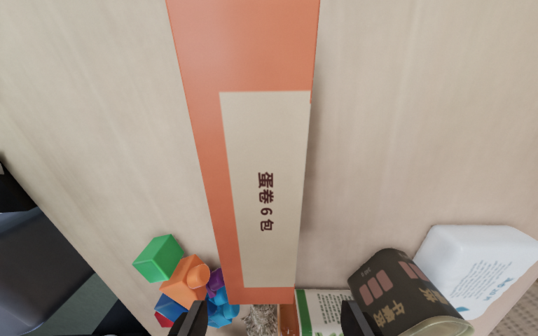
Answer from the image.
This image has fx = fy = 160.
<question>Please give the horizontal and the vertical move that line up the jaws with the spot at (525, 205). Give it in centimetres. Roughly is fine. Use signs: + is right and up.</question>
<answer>(+31, +3)</answer>
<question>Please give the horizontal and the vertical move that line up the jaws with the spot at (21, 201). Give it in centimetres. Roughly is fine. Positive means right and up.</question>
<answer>(-30, +4)</answer>
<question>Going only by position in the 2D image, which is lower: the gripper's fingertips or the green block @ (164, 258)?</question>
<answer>The gripper's fingertips.</answer>
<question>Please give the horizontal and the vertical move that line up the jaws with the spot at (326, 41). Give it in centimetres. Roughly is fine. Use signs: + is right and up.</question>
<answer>(+4, +19)</answer>
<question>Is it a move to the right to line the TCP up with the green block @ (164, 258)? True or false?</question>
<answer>False.</answer>
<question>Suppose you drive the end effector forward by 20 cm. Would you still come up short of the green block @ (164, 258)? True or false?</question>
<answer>False.</answer>
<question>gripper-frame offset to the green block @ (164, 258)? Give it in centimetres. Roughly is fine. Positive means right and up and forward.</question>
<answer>(-13, -4, +9)</answer>
